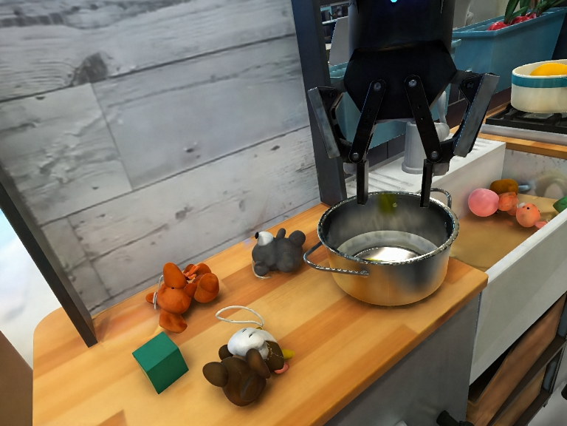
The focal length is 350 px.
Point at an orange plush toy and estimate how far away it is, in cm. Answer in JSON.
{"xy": [176, 296], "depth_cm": 34.8}
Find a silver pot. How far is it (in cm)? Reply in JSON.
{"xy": [379, 229], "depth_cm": 40.7}
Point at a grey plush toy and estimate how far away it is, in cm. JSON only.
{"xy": [280, 248], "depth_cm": 39.2}
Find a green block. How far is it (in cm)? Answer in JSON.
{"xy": [165, 371], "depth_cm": 28.6}
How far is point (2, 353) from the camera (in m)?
0.85
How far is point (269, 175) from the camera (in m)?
0.46
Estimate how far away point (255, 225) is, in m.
0.47
